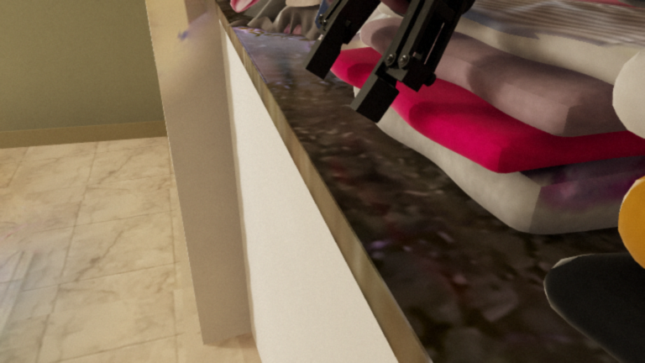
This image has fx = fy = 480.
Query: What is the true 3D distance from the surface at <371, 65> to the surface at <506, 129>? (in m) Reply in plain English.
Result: I'd say 0.116 m.
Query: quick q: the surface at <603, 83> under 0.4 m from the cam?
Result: yes
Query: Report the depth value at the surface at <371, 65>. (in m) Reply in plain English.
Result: I'd say 0.298 m.
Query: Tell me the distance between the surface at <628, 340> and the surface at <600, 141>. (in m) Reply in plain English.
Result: About 0.115 m apart.
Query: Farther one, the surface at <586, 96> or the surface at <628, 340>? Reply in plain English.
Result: The more distant is the surface at <586, 96>.
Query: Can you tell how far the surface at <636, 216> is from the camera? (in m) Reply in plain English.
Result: About 0.110 m from the camera.
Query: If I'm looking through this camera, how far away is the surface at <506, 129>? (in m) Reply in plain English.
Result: About 0.204 m from the camera.
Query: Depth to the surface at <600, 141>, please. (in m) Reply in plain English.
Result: Close to 0.202 m.
